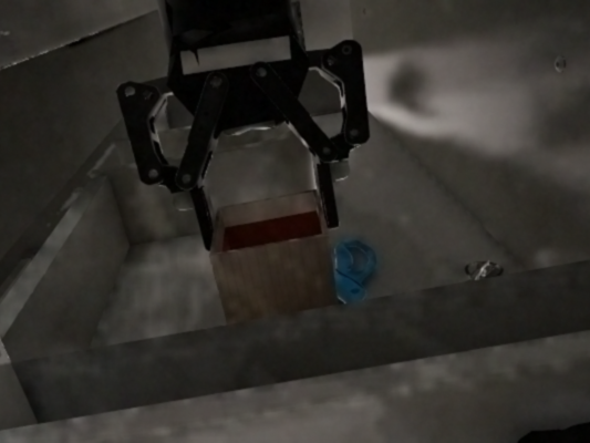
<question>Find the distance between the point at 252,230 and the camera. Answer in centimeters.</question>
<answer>Around 35 centimeters.</answer>
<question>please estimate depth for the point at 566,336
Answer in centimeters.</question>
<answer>Around 22 centimeters.</answer>
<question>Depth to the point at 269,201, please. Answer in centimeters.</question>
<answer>Around 34 centimeters.</answer>
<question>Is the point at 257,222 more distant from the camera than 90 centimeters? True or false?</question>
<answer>False.</answer>
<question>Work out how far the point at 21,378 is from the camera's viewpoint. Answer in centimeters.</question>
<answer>Around 24 centimeters.</answer>
